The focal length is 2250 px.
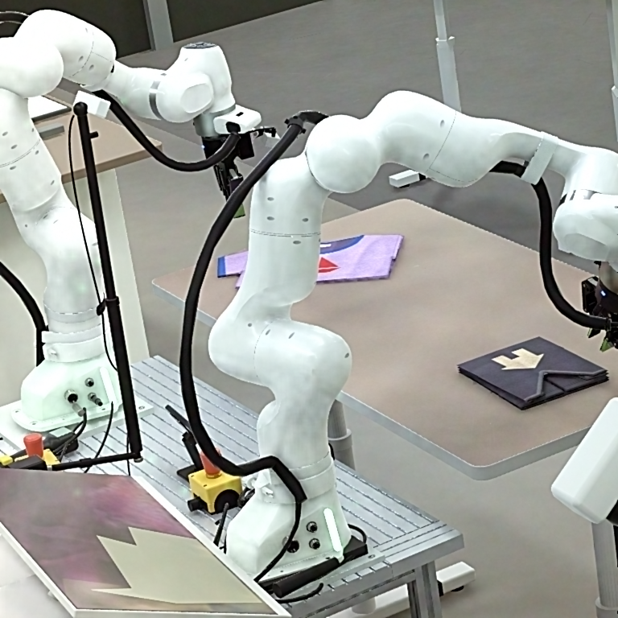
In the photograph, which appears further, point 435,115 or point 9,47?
point 9,47

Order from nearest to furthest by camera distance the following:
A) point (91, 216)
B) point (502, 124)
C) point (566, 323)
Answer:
1. point (502, 124)
2. point (566, 323)
3. point (91, 216)

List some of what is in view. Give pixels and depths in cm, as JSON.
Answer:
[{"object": "folded shirt", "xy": [559, 370], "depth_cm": 375.8}]

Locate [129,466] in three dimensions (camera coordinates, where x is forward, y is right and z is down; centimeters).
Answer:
(404.3, -32.2, 28.3)

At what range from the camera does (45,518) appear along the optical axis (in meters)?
3.536

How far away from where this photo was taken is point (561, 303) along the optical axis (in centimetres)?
355.3

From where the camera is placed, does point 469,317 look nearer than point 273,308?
No

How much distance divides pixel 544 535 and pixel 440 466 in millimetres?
479

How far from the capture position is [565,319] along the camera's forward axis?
4.005m

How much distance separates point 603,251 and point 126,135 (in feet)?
8.692

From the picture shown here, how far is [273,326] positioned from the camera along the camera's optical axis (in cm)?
346.1

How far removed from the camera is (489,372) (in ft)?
12.445

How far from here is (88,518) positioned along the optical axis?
3.580m

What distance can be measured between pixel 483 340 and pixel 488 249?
0.460m

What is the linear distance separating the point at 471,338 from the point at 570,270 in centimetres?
33.4

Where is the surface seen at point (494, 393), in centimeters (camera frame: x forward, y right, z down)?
(374.9, 30.9, 14.0)

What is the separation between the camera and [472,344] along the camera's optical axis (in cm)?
396.4

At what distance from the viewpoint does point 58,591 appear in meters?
3.242
